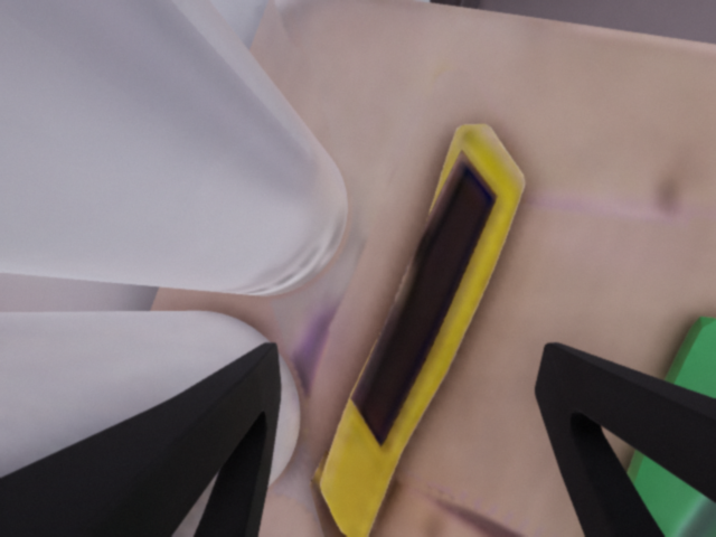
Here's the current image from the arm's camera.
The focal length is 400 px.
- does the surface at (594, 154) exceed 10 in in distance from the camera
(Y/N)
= N
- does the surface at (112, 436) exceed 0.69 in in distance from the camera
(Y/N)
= Y
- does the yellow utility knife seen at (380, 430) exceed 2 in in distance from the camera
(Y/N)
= Y
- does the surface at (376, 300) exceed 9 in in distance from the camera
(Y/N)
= N
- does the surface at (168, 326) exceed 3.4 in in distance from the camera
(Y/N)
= Y
